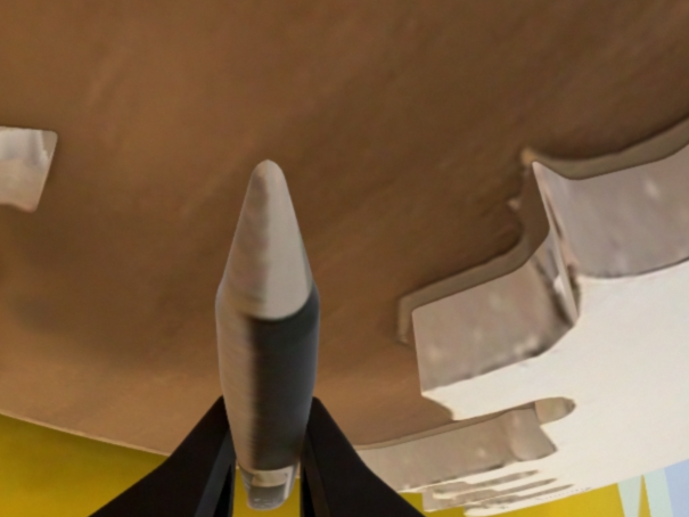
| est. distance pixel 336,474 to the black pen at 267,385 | 2 cm. |
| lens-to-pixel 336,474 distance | 8 cm. |
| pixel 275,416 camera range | 8 cm. |
